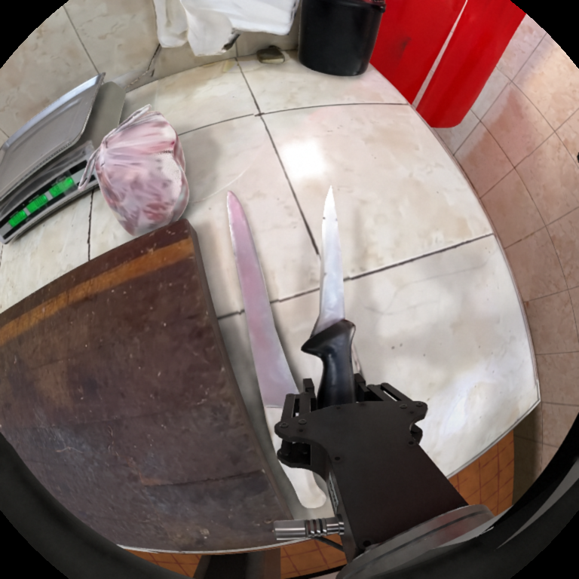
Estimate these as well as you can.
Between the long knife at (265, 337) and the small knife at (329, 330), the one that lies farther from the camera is the long knife.
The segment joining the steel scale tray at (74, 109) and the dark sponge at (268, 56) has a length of 42 cm.
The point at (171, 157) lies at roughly 25 cm from the camera.
